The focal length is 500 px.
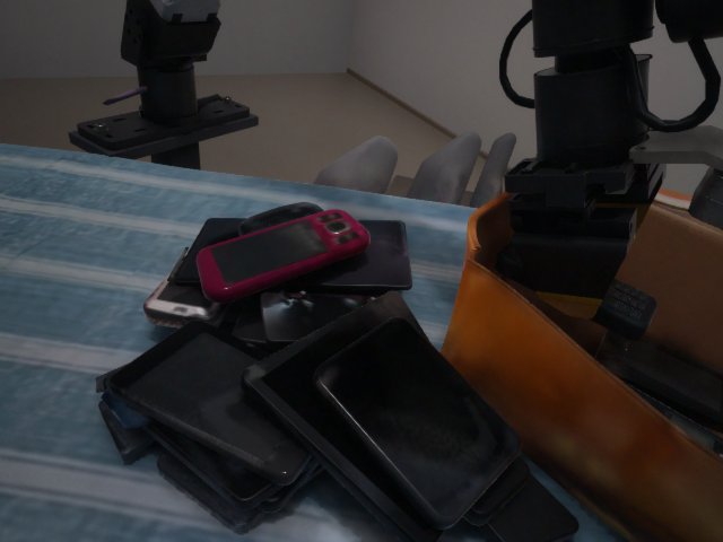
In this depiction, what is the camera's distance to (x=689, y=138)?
0.25 m

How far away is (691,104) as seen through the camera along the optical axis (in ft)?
4.13

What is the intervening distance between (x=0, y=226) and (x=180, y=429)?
28.5 centimetres

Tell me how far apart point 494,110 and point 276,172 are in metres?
0.85

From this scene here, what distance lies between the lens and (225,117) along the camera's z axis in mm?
626

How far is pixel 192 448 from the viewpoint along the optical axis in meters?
0.24

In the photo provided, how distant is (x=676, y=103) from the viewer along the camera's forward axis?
4.236 feet

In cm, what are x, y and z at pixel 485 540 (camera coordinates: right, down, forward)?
(6.0, 13.0, 24.0)

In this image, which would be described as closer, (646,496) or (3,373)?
(646,496)

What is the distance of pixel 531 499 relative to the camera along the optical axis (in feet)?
0.81

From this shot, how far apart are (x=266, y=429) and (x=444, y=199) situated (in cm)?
94.5

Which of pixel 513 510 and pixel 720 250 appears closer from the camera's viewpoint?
pixel 513 510

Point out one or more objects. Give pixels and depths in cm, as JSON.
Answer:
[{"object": "pink phone", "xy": [271, 254], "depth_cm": 30.7}, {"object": "black slab", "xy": [260, 382], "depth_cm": 24.0}]

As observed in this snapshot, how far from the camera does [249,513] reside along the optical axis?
23.2cm

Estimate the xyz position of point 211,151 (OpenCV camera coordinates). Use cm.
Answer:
(-49.5, -39.4, 164.8)

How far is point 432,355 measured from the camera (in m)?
0.27

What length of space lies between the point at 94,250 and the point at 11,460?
0.18m

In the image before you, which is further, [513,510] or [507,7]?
[507,7]
